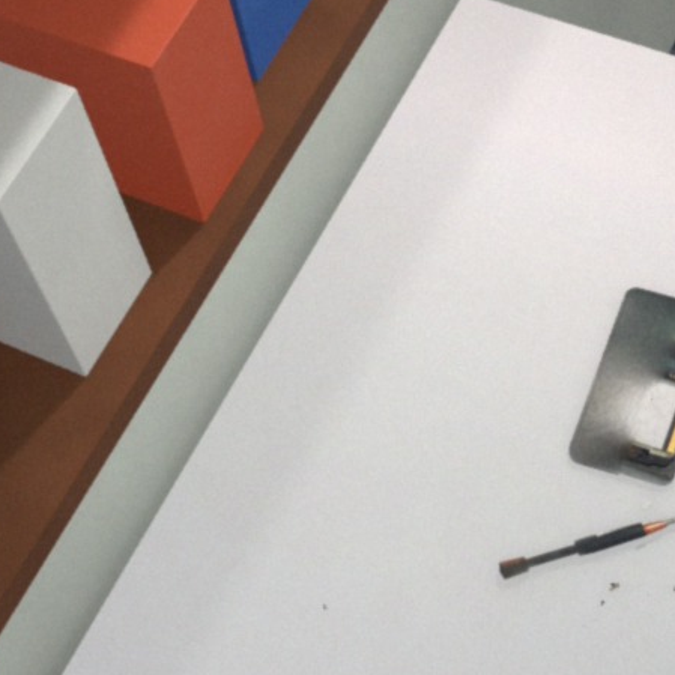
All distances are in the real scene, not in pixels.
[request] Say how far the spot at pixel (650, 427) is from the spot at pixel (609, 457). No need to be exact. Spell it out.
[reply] four centimetres
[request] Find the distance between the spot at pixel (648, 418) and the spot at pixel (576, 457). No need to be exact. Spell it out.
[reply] six centimetres
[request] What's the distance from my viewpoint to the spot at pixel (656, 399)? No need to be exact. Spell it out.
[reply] one hundred twenty-seven centimetres
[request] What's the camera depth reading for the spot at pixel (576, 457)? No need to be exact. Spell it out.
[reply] one hundred twenty-five centimetres
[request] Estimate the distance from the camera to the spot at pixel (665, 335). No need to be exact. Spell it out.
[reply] one hundred twenty-nine centimetres
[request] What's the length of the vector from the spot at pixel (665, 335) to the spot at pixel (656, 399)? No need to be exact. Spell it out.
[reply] five centimetres
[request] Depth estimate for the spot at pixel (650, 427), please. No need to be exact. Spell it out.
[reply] one hundred twenty-six centimetres
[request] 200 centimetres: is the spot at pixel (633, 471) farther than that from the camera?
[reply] no
